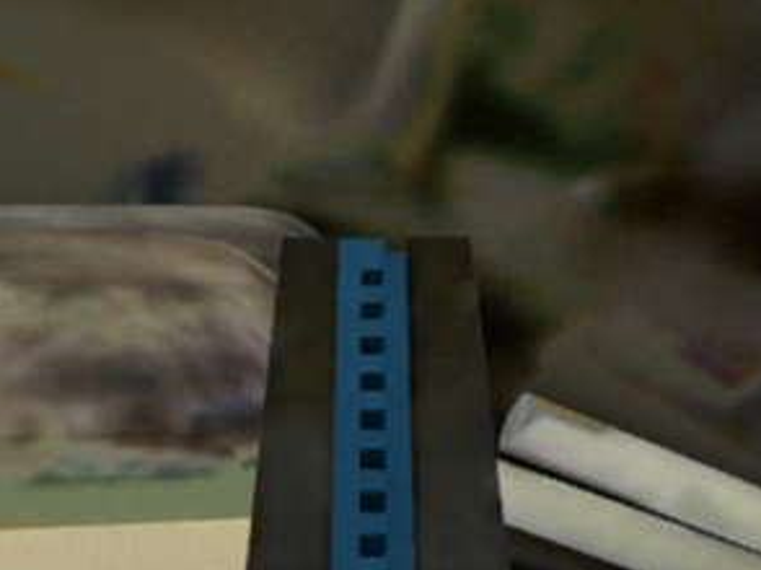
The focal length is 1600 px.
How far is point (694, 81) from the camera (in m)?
0.417
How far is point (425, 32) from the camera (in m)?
0.395
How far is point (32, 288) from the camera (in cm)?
22.5
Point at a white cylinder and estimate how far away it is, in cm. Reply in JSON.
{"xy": [658, 490], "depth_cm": 42.6}
